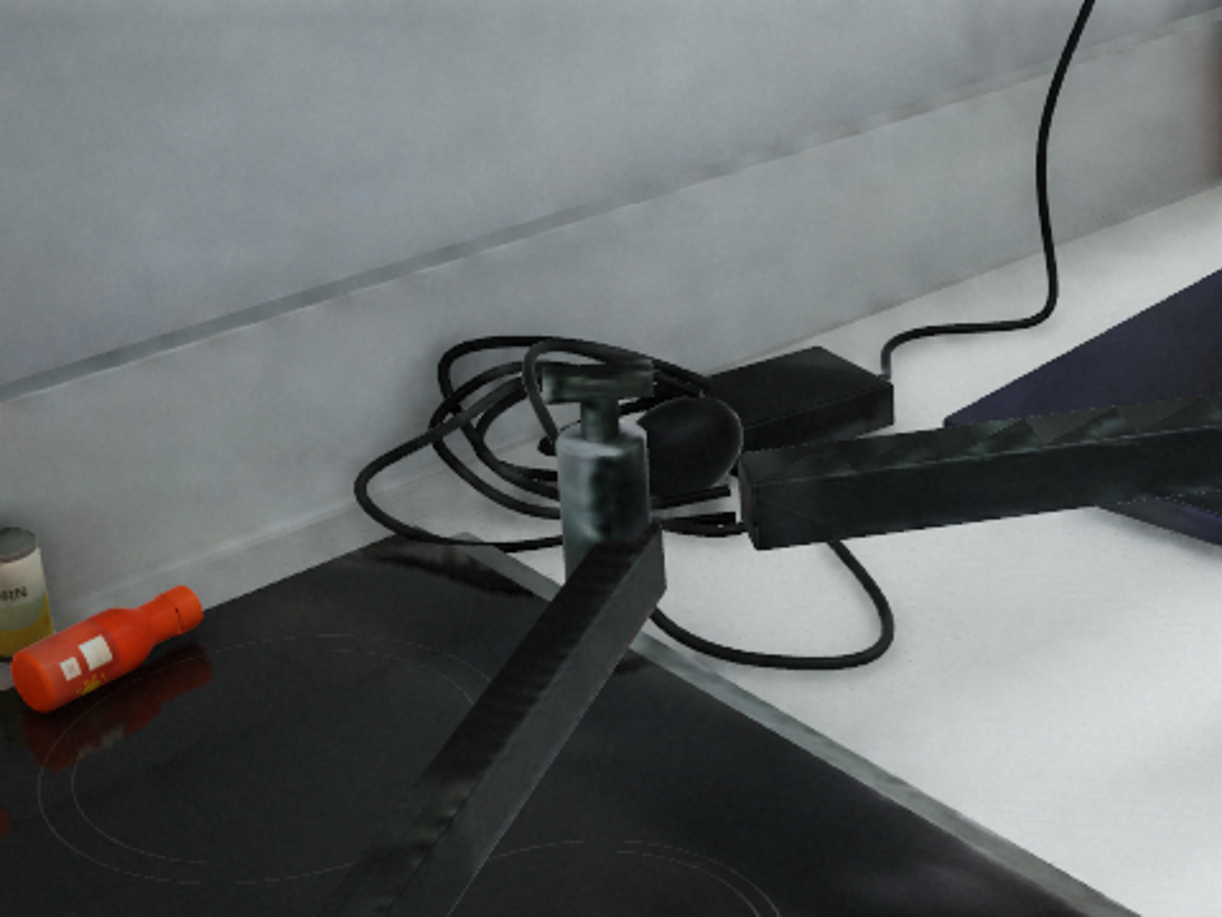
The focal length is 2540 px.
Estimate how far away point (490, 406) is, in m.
1.154
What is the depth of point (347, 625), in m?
1.064
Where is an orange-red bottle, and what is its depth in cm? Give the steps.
Pixel: (100, 640)
Edge pixels: (17, 690), (198, 599)
Size in the image = sqrt((198 - 17)**2 + (690 - 599)**2) = 203 px
True size ~ 8.2 cm
Distance from the camera = focal length * true size / size in the image = 2540 * 8.2 / 203 = 102.6 cm
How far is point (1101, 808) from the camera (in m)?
0.926
